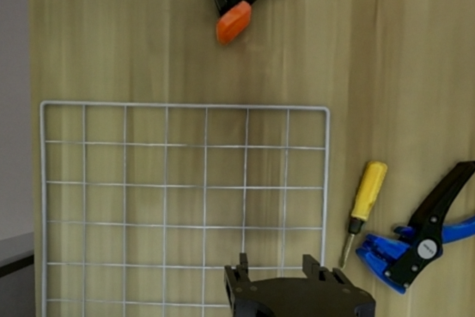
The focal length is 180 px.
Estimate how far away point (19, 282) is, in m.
0.277
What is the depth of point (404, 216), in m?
0.227
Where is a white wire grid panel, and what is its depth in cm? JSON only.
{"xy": [42, 117], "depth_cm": 21.8}
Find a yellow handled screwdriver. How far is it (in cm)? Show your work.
Pixel: (368, 199)
Edges: (340, 266), (379, 162)
Apparent size = √((379 − 340)² + (266 − 162)²) = 111 px
Actual size ≈ 13.1 cm
Depth = focal length × actual size ÷ apparent size = 180 × 13.1 ÷ 111 = 21.2 cm
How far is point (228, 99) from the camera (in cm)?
22.2
